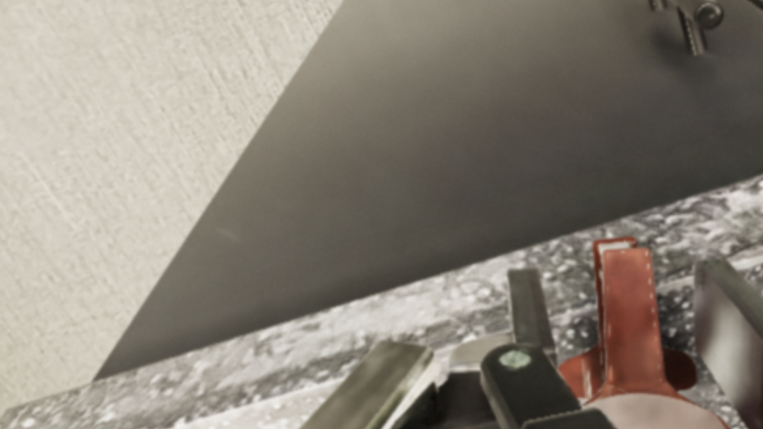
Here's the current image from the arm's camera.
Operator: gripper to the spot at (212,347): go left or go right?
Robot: Horizontally, the spot at (212,347) is offset from the gripper to the left.
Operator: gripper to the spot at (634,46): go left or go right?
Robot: Horizontally, the spot at (634,46) is offset from the gripper to the right.
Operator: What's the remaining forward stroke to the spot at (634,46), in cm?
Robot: The spot at (634,46) lies ahead of the gripper tips, along the gripper axis, by 21.8 centimetres.
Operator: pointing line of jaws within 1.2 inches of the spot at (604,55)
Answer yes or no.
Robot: No.
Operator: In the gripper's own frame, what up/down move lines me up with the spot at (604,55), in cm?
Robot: The up/down move of the end effector in its own frame that lines it up with the spot at (604,55) is 3.4 centimetres up.
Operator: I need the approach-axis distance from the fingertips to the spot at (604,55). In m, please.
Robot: The approach depth from the fingertips to the spot at (604,55) is about 0.220 metres.
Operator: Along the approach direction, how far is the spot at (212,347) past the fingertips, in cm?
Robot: To be level with the spot at (212,347), the gripper must still advance 6.3 centimetres.
